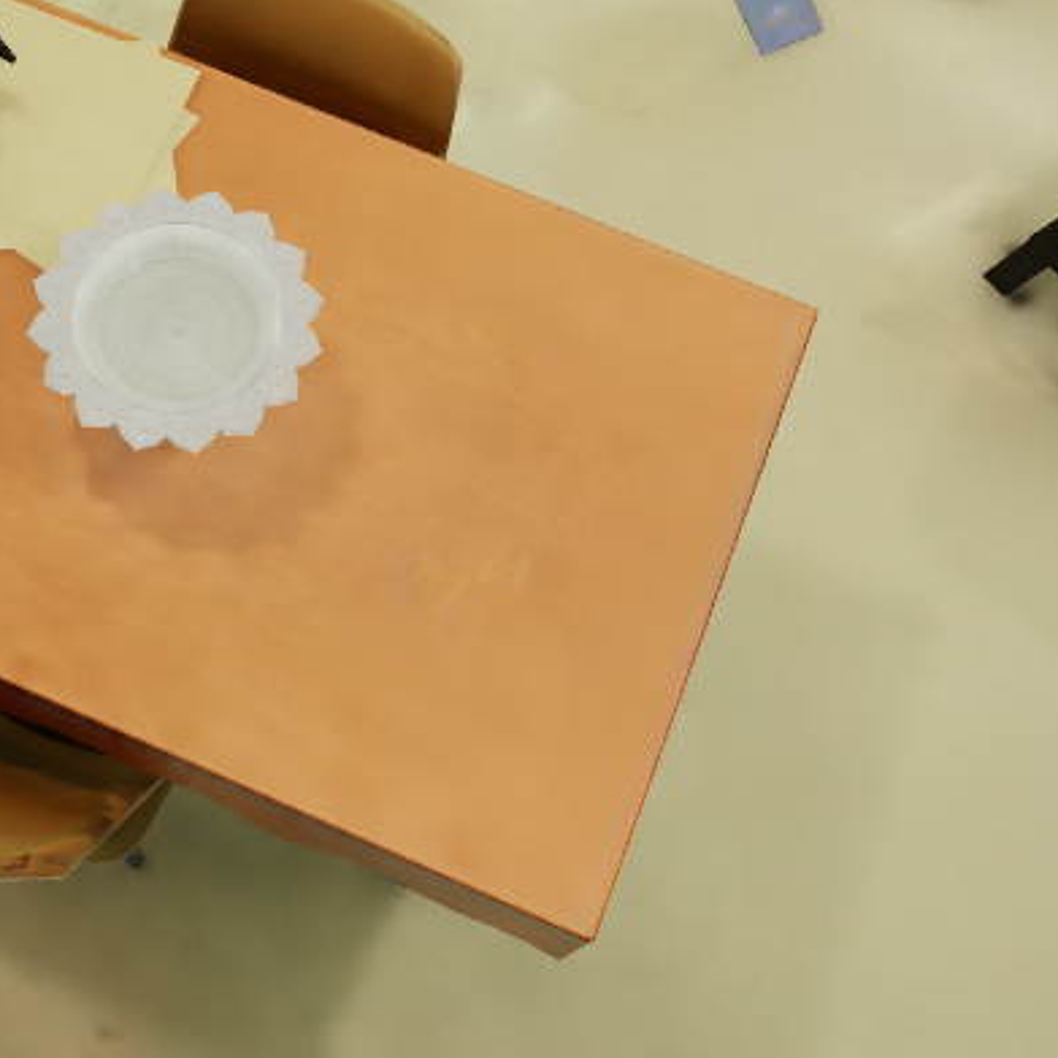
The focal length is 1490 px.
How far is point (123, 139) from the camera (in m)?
1.835
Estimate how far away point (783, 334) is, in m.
1.804
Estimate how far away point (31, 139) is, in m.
1.827
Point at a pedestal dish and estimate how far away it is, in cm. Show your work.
Location: (144, 315)
Endpoints: (46, 308), (316, 334)
Apparent size = sqrt((316 - 46)^2 + (334 - 308)^2) = 271 px
Physical size: about 28.8 cm
Distance = focal length * physical size / apparent size = 1490 * 28.8 / 271 = 158.3 cm
